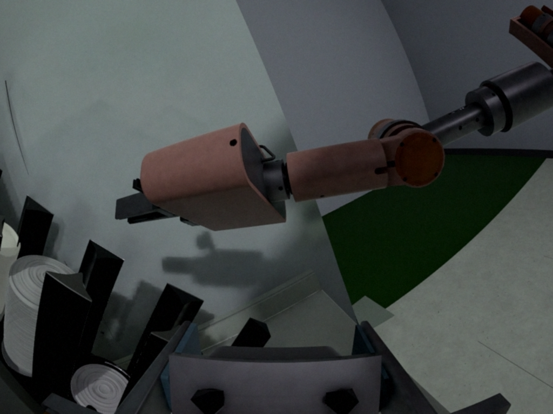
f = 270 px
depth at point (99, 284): 26 centimeters
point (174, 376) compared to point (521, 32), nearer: point (174, 376)
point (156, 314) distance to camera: 29 centimeters
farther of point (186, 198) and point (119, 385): point (119, 385)
